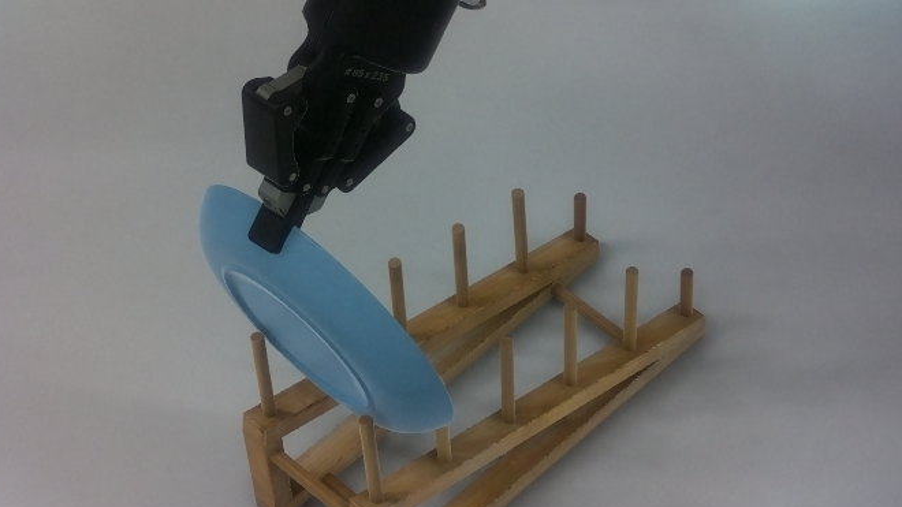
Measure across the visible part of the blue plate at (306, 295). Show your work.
Actual size ≈ 18.8 cm
Edges: (202, 199), (433, 430)
Size in pixels = √((433 - 202)² + (430 - 199)²) = 327 px
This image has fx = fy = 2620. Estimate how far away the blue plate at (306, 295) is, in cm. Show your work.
Depth = focal length × actual size / size in pixels = 2620 × 18.8 / 327 = 150.6 cm
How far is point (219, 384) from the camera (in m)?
1.779
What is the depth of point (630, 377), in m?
1.735
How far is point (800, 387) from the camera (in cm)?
173.8
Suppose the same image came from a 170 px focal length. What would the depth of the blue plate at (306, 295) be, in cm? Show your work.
Depth = focal length × actual size / size in pixels = 170 × 18.8 / 327 = 9.8 cm
